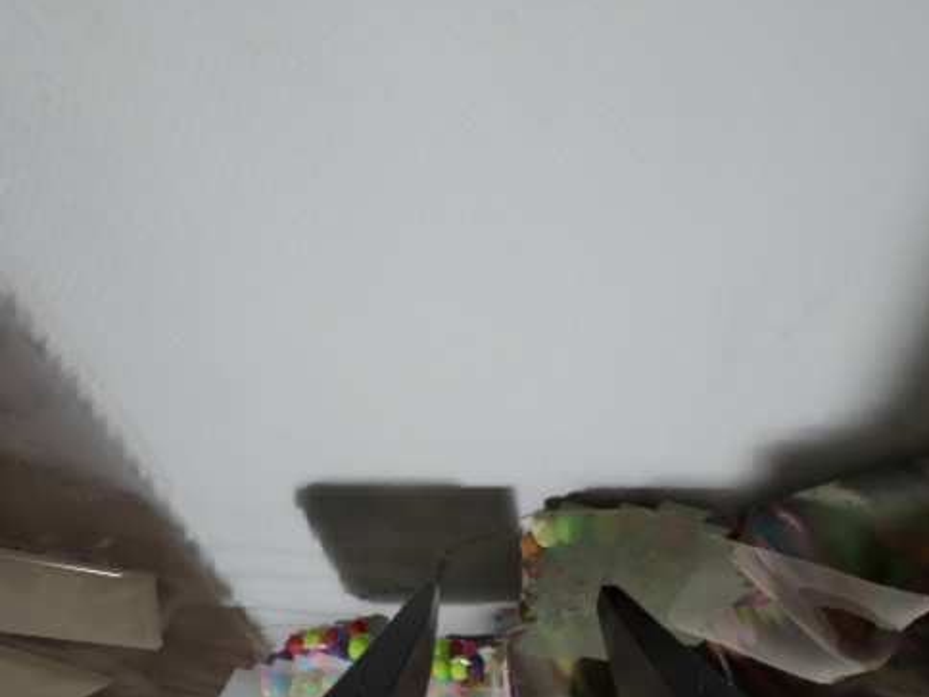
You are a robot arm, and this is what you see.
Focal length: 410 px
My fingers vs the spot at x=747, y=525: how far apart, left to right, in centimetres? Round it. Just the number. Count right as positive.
7

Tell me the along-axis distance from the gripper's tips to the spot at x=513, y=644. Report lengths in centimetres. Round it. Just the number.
3

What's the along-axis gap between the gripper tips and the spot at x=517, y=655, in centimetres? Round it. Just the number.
2

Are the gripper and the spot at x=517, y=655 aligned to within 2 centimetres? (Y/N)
N

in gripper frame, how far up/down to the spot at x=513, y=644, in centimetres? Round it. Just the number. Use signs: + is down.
5

